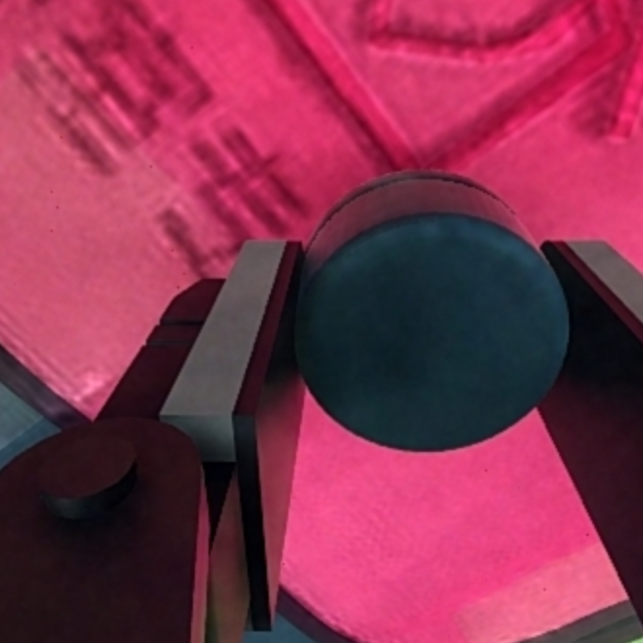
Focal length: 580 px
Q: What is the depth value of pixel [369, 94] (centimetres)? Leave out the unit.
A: 9.2
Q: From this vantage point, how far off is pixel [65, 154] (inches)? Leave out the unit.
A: 3.9
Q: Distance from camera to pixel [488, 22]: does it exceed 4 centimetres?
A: Yes.
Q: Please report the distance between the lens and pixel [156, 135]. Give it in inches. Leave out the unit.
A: 3.8
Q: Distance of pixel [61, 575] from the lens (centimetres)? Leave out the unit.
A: 3.0
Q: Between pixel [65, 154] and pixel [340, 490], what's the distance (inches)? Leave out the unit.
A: 3.4
